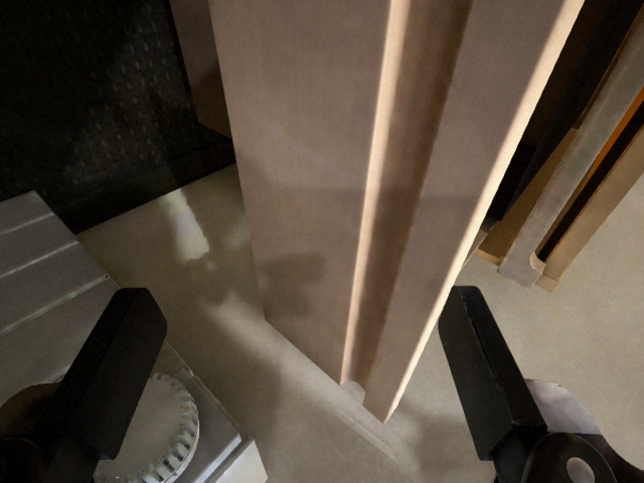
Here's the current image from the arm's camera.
Compute the depth of point 22,151 in camera coordinates.
512 millimetres
Where along the depth axis is point 553,82, counting from the camera?
433 millimetres
point 228,403 further from lens than point 51,452
Yep
Please verify whether the lens is less than 200 millimetres from point 264,323.
Nope
How far into the scene is point 172,65, counting from the camera?
621 millimetres
